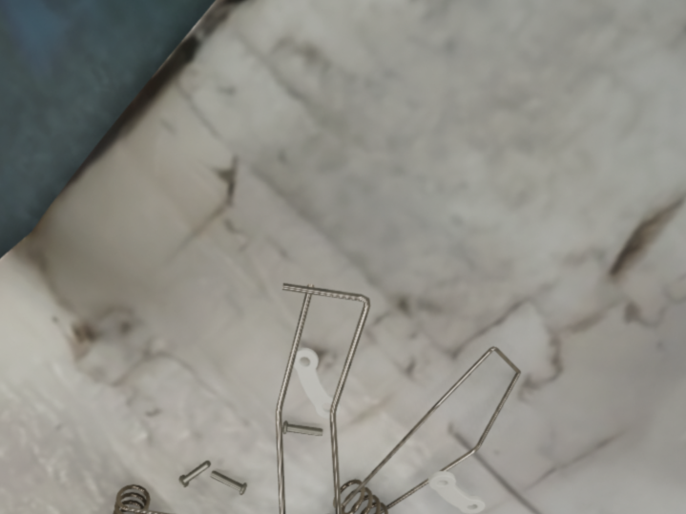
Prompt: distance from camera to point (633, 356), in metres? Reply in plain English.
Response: The estimated depth of point (633, 356) from the camera is 0.139m.

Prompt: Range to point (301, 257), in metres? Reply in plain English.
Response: The range from the camera to point (301, 257) is 0.134m.

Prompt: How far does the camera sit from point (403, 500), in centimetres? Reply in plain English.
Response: From the viewpoint of this photo, point (403, 500) is 15.9cm away.

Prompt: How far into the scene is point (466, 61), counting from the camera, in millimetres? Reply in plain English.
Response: The estimated depth of point (466, 61) from the camera is 115mm.

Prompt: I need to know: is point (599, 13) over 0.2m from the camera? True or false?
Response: False.

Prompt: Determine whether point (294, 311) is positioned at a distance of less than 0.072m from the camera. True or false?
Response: False.

